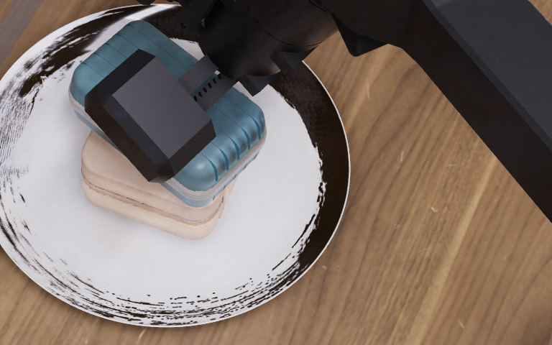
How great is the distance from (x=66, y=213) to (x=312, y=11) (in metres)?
0.325

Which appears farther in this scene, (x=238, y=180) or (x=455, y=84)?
(x=238, y=180)

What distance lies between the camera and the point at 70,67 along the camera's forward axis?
886 millimetres

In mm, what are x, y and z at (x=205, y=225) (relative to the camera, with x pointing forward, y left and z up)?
(815, 47, -35)

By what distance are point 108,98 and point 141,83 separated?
0.019 metres

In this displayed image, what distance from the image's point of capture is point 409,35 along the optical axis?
1.633 ft

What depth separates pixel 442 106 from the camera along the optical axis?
914mm

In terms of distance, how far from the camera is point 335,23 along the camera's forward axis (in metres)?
0.577

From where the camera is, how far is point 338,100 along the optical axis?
0.906m

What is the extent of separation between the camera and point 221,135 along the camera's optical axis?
29.99 inches

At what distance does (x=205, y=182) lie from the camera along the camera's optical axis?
758mm

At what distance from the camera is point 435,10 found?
18.68 inches

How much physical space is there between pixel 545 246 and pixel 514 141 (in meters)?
0.421

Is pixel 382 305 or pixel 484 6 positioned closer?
pixel 484 6

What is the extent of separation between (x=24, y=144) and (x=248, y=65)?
26.9cm

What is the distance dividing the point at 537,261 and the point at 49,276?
0.337 metres

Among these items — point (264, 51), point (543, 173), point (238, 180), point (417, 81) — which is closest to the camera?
point (543, 173)

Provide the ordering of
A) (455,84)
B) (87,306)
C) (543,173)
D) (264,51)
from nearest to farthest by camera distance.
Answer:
(543,173), (455,84), (264,51), (87,306)

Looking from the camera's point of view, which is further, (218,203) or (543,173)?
(218,203)

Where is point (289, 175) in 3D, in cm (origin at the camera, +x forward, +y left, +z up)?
(86.5, -0.9, -0.2)

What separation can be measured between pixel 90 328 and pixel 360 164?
22.8 centimetres

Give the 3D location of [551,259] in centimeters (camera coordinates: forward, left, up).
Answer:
(85.9, -19.4, -6.1)

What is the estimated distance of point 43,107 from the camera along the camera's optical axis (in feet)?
2.851
